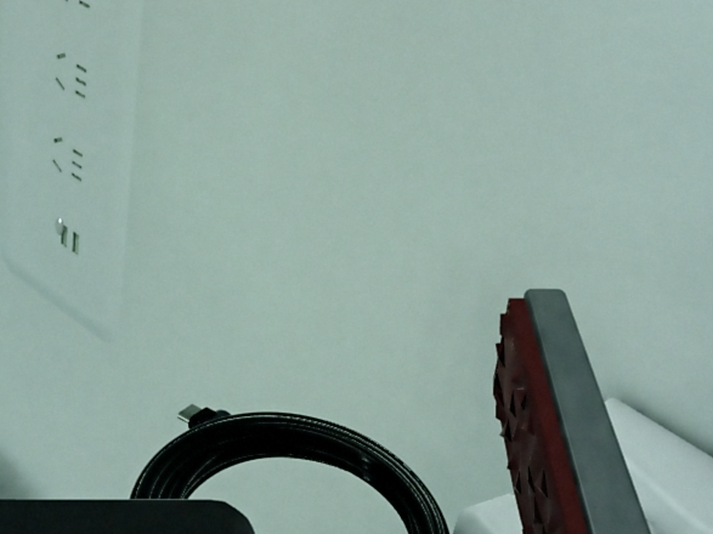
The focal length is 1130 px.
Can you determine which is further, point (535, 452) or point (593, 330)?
point (593, 330)

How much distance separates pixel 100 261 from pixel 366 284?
0.16 metres

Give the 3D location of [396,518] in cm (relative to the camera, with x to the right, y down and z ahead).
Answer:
(1.6, 10.1, 45.9)

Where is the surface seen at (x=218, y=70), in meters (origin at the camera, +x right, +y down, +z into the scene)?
(-0.055, -0.077, 0.441)

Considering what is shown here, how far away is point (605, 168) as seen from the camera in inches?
13.69

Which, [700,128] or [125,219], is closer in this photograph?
[700,128]

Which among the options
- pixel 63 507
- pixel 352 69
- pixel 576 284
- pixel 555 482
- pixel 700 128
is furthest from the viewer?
pixel 352 69

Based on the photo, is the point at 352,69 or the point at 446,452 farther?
the point at 446,452

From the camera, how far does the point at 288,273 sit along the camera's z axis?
1.485 ft

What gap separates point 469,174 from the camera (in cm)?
38.0

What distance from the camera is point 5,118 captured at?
54.5 cm

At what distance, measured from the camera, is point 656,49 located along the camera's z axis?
1.067 feet

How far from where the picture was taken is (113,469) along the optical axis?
58.7 centimetres

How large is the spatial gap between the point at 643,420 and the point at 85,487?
352 mm

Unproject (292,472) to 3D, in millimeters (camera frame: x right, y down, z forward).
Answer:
(-28, 90, 492)

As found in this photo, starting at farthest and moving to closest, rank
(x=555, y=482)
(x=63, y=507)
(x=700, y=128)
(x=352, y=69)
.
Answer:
(x=352, y=69)
(x=700, y=128)
(x=555, y=482)
(x=63, y=507)

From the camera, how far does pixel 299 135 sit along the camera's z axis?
424 millimetres

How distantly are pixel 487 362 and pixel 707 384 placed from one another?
0.08m

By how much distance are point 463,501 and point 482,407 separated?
0.04 metres

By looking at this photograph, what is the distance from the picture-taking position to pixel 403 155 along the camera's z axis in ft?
1.30

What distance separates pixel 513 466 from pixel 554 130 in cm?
22.4

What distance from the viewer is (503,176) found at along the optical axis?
372 millimetres

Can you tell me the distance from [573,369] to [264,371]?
0.35 metres
